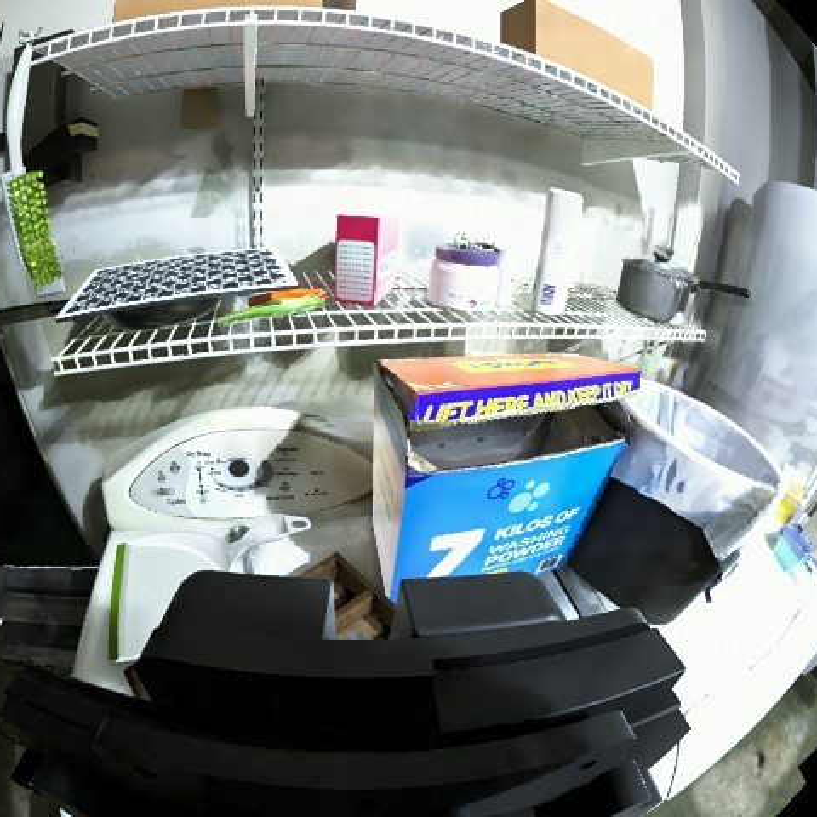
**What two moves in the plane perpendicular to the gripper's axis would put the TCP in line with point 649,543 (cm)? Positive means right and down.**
(+36.3, +14.6)

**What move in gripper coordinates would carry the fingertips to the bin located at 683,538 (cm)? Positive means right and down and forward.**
(+38.5, +12.1, +17.6)

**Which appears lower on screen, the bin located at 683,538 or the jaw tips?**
the jaw tips

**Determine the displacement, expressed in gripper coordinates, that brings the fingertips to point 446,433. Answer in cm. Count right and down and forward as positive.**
(+12.3, +5.8, +38.7)

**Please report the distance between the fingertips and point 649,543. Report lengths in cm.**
44.4

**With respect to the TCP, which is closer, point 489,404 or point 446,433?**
point 489,404

